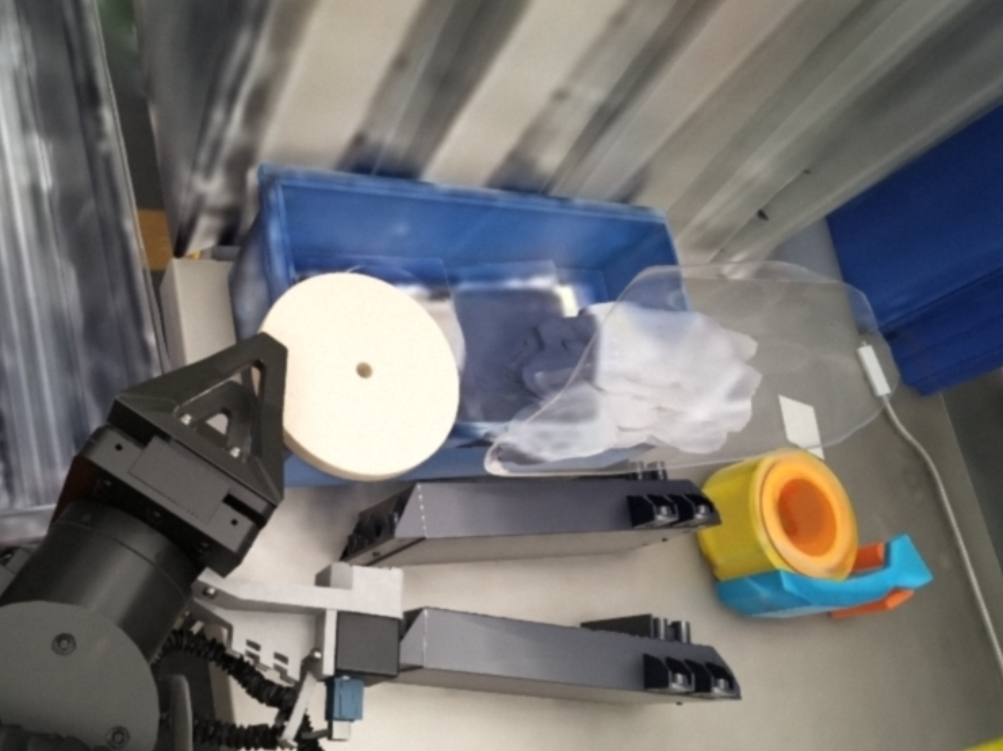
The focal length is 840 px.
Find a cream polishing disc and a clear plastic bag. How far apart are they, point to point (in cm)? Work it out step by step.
Cream polishing disc: pixel (366, 418), depth ~ 38.0 cm
Clear plastic bag: pixel (820, 344), depth ~ 44.2 cm
Offset in the image plane ~ 24.1 cm
Depth offset = 44.2 - 38.0 = 6.2 cm
Distance = sqrt(offset in the image plane**2 + depth offset**2) = sqrt(24.1**2 + 6.2**2) = 24.9 cm
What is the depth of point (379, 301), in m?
0.40
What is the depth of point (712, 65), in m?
0.48
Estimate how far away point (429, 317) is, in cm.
41.0
